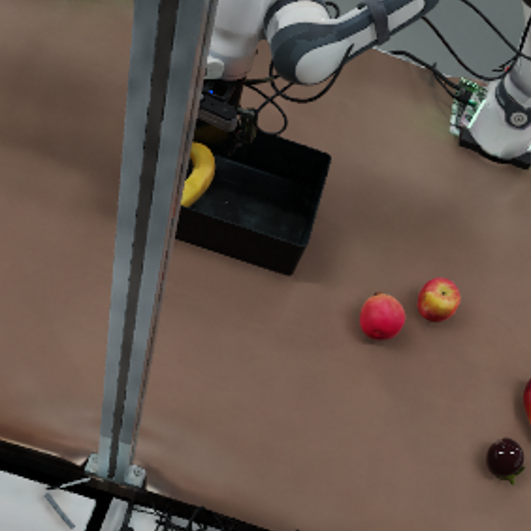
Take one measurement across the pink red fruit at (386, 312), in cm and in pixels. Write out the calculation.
Real size ≈ 7.9 cm
Edge pixels: (365, 334), (398, 301)
Apparent size = √((398 - 365)² + (334 - 301)²) = 47 px
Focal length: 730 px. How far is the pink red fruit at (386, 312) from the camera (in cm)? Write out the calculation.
Depth = focal length × real size / apparent size = 730 × 7.9 / 47 = 122.7 cm
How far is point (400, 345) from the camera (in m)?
1.291
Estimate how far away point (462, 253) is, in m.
1.464
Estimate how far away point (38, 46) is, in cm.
145.9
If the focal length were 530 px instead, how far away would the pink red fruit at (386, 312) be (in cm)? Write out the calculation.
Depth = focal length × real size / apparent size = 530 × 7.9 / 47 = 89.1 cm
